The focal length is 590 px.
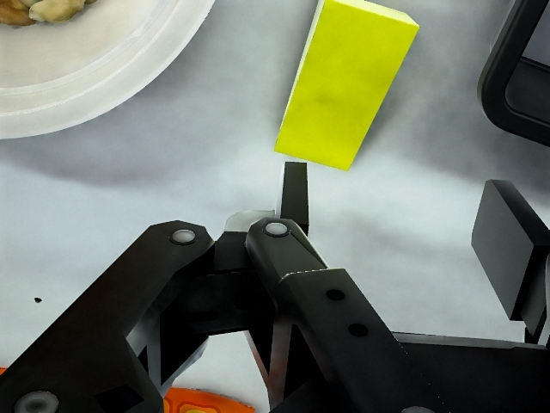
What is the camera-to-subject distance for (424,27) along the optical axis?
20.4 centimetres

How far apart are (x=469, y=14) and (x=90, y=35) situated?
12.6 cm

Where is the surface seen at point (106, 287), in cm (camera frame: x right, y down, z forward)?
(-2.9, 1.4, 10.0)

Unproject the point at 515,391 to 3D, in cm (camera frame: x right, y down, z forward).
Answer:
(3.6, 2.8, 8.9)

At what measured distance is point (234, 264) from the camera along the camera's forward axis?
120 mm

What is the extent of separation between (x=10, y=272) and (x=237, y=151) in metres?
0.115

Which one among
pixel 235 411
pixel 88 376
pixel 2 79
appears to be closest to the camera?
pixel 88 376

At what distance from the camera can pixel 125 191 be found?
0.236 metres

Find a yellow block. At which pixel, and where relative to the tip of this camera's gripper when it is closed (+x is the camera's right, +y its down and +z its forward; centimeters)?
[341, 96], offset (-1.0, -3.5, 3.1)

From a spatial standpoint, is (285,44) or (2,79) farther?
(285,44)

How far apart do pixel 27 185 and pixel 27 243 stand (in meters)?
0.027

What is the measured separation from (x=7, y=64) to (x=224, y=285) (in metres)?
0.116

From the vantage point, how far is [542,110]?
0.559 ft

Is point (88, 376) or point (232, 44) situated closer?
point (88, 376)

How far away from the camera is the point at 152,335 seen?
0.102 meters

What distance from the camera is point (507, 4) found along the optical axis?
0.199 m

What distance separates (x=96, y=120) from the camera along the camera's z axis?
8.78 inches

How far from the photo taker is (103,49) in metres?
0.173
